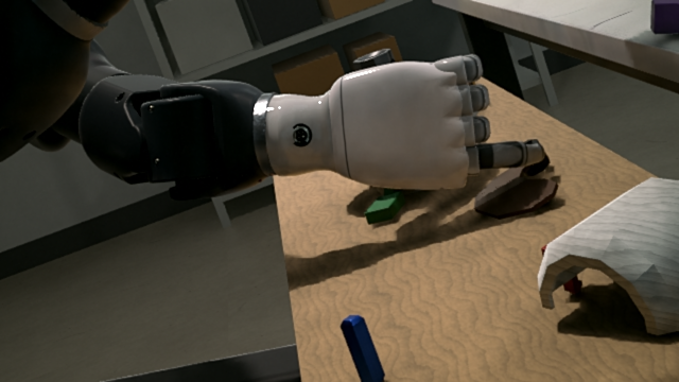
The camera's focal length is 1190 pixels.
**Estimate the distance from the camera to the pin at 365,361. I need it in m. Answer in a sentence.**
The estimated depth of the pin at 365,361 from the camera is 0.568 m.

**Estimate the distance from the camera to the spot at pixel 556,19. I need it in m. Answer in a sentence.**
The estimated depth of the spot at pixel 556,19 from the camera is 0.858 m.

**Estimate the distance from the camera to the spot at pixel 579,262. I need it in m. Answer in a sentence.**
The estimated depth of the spot at pixel 579,262 from the camera is 0.530 m.

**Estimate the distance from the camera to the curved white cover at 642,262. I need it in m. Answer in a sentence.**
The estimated depth of the curved white cover at 642,262 from the camera is 0.511 m.

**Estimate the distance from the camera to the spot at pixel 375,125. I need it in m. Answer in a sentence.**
The estimated depth of the spot at pixel 375,125 from the camera is 0.760 m.

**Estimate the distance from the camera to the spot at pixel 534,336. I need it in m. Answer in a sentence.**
The estimated depth of the spot at pixel 534,336 from the camera is 0.564 m.

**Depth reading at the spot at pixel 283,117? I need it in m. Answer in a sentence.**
Measured from the camera, the spot at pixel 283,117 is 0.766 m away.

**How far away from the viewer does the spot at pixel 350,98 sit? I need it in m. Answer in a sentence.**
The spot at pixel 350,98 is at a depth of 0.764 m.

